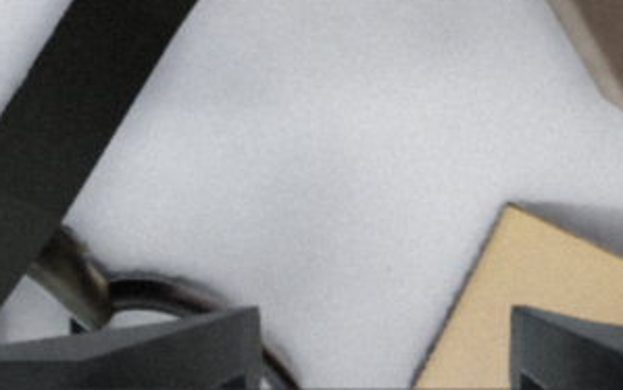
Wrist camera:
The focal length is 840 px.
Between the spot at (190,357) and the black strip at (94,30), the lens is nearest to the spot at (190,357).
Of the spot at (7,142) and the spot at (496,293), the one with the larger depth is the spot at (496,293).
Looking at the spot at (67,382) and the spot at (615,272), the one further back is the spot at (615,272).
From where the picture was taken, the spot at (21,144) is about 0.205 m away.
The spot at (215,345) sits 0.125 m from the camera.
As the crow flies, the black strip at (94,30) to the spot at (496,293) is 0.146 m.
The spot at (215,345) and the spot at (7,142) are 0.103 m apart.
